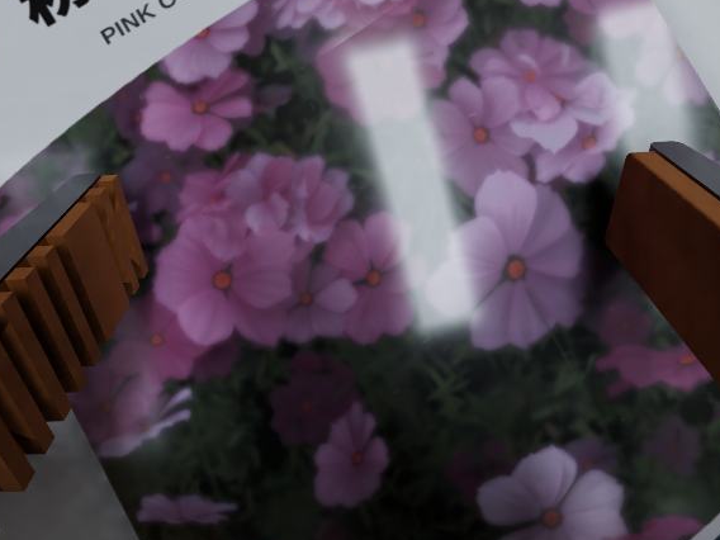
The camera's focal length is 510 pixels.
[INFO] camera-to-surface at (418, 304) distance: 0.079 m
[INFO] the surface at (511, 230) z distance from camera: 0.079 m
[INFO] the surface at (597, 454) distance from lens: 0.080 m
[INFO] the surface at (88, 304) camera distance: 0.060 m
